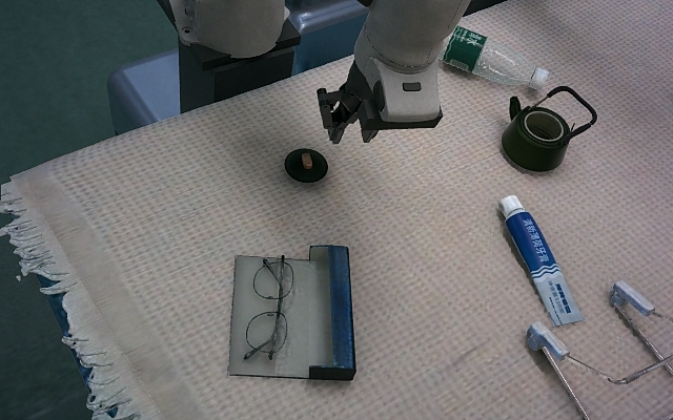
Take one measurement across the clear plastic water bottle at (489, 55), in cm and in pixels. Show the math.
Physical size ≈ 5.8 cm
Opposite edges: (481, 76), (495, 41)
Size in the image = √((495 − 481)² + (76 − 41)²) = 38 px
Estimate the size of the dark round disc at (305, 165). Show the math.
Physical size ≈ 6.1 cm
Opposite edges: (283, 165), (327, 165)
Size in the image = 327 − 283 = 44 px
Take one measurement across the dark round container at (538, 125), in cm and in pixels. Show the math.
Physical size ≈ 14.3 cm
Opposite edges: (510, 160), (571, 88)
Size in the image = √((571 − 510)² + (160 − 88)²) = 94 px
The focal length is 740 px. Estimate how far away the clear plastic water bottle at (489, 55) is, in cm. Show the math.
Distance from the camera = focal length × physical size / size in the image = 740 × 5.8 / 38 = 112.9 cm
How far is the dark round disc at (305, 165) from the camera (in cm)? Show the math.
Distance from the camera = focal length × physical size / size in the image = 740 × 6.1 / 44 = 102.6 cm
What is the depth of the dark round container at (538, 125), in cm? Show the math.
Distance from the camera = focal length × physical size / size in the image = 740 × 14.3 / 94 = 112.6 cm
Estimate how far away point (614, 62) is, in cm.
128.9
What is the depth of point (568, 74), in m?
1.252
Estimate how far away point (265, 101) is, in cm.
111.0
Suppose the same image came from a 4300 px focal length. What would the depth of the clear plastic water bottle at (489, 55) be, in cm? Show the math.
Distance from the camera = focal length × physical size / size in the image = 4300 × 5.8 / 38 = 656.3 cm
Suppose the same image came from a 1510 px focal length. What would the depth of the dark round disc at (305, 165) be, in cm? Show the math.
Distance from the camera = focal length × physical size / size in the image = 1510 × 6.1 / 44 = 209.3 cm
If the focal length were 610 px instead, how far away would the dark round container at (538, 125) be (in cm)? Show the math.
Distance from the camera = focal length × physical size / size in the image = 610 × 14.3 / 94 = 92.8 cm
